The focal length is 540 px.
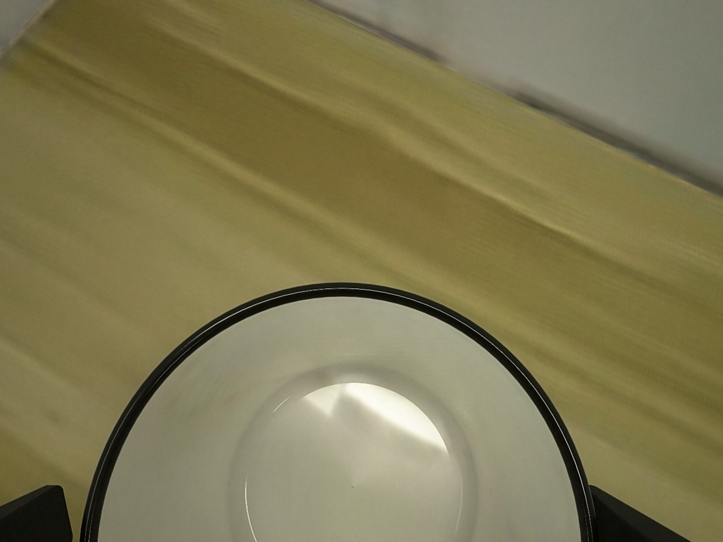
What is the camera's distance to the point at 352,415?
17.6 centimetres

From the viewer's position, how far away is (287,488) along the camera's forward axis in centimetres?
16.9

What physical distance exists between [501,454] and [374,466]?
0.053 meters

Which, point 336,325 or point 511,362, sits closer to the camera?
point 511,362

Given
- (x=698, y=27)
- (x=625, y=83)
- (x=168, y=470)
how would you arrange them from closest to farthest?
(x=168, y=470) < (x=698, y=27) < (x=625, y=83)

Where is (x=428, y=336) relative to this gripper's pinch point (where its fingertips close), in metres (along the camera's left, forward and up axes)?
(-0.022, 0.009, 0.033)

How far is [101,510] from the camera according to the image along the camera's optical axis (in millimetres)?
90

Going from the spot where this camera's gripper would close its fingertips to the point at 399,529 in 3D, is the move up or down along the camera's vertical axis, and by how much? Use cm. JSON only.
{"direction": "down", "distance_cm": 3.2}

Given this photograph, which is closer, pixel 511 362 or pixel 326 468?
pixel 511 362

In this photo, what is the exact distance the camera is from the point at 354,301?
0.104 m

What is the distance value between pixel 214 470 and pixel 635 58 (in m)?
0.191

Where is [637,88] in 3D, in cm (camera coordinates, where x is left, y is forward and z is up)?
(-10.0, 19.4, 6.6)

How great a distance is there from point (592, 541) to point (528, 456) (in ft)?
0.080

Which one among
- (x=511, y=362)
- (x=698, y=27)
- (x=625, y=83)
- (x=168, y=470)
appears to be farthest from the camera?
(x=625, y=83)

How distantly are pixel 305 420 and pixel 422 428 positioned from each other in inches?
1.51

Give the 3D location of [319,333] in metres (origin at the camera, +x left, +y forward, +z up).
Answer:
(0.010, 0.130, -0.015)

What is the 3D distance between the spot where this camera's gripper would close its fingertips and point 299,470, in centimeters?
6.8

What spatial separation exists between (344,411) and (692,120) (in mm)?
162

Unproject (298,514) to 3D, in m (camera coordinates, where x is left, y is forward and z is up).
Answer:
(0.020, 0.167, -0.076)

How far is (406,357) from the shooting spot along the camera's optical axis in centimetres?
14.6

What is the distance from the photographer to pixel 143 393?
0.095 metres

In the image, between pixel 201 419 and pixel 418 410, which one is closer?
pixel 201 419

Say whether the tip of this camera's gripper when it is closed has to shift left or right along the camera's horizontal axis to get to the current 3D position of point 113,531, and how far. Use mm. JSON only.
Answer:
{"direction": "left", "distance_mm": 36}

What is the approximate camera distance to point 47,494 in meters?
0.098

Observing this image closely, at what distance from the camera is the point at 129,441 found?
95 mm

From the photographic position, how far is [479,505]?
6.29 inches
